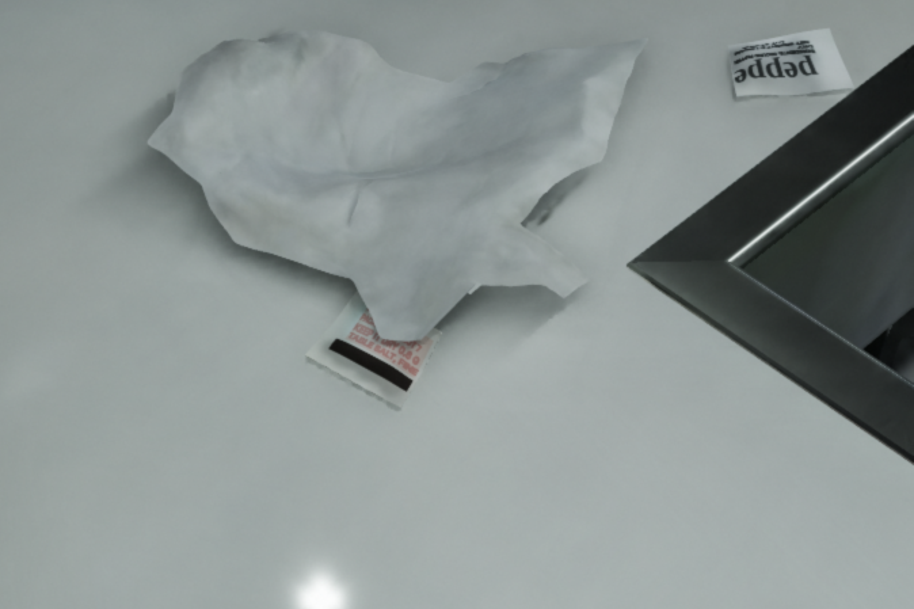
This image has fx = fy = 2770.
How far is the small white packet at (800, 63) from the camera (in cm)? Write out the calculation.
Actual size ≈ 2.8 cm
Edge pixels: (732, 73), (840, 58)
Size in pixels = √((840 − 732)² + (73 − 58)²) = 109 px
Depth = focal length × actual size ÷ size in pixels = 2770 × 2.8 ÷ 109 = 71.2 cm
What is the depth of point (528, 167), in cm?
66.1
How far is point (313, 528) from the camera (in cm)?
62.3
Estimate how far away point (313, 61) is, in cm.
71.2
